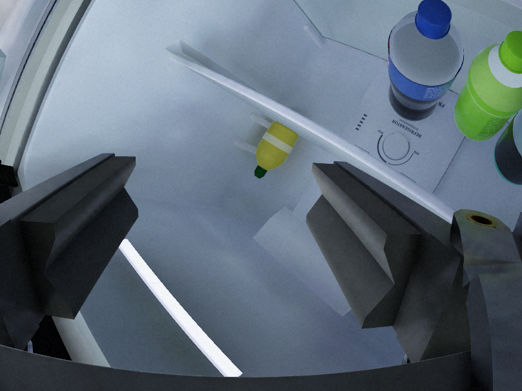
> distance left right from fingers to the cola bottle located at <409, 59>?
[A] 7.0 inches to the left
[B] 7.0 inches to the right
B
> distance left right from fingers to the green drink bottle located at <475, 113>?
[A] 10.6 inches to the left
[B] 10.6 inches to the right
B
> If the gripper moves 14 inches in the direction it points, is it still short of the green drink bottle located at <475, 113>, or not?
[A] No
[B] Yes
A
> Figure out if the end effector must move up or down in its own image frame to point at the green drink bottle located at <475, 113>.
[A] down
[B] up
B
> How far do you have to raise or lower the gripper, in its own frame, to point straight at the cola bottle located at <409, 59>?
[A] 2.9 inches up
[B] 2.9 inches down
A
